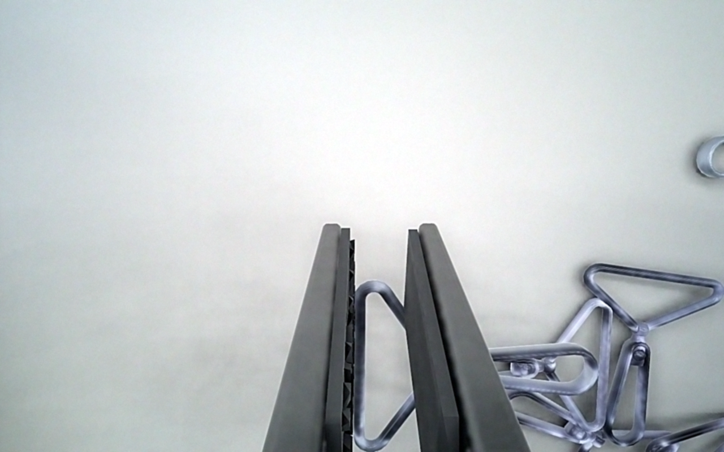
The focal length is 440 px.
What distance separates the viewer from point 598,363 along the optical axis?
15.7 cm

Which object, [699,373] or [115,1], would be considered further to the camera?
[699,373]

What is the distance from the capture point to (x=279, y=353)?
0.150m

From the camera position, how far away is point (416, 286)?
8.4 cm

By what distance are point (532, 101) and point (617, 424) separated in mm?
124

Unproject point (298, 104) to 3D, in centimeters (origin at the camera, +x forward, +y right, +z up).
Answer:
(13.3, -1.9, 3.7)

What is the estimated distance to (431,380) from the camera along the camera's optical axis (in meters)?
0.065

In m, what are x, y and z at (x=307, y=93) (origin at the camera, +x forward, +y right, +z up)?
(0.132, -0.016, 0.040)

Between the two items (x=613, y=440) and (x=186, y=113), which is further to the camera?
(x=613, y=440)

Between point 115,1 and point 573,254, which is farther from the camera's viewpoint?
point 573,254

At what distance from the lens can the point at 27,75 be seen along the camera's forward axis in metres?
0.127

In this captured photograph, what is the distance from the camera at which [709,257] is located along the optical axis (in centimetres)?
15.1

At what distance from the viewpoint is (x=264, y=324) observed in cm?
14.7

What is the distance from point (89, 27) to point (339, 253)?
0.103m

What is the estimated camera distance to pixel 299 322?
0.070 m

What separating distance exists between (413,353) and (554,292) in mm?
85

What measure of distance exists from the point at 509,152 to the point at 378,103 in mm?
45

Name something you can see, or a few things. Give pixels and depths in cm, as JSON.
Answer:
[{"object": "metal hook", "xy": [597, 421], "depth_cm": 15.4}]
